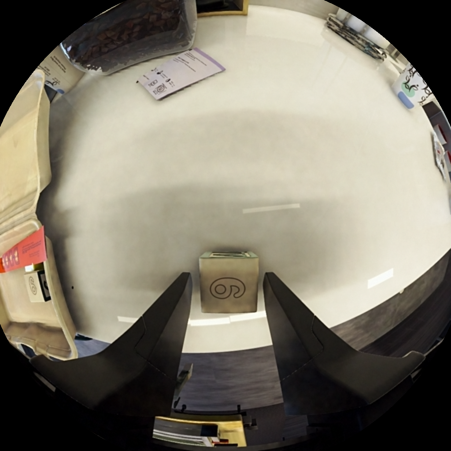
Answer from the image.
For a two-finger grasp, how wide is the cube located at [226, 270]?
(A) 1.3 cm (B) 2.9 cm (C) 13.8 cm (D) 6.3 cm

B

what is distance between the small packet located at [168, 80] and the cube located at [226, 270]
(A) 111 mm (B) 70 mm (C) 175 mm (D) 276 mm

C

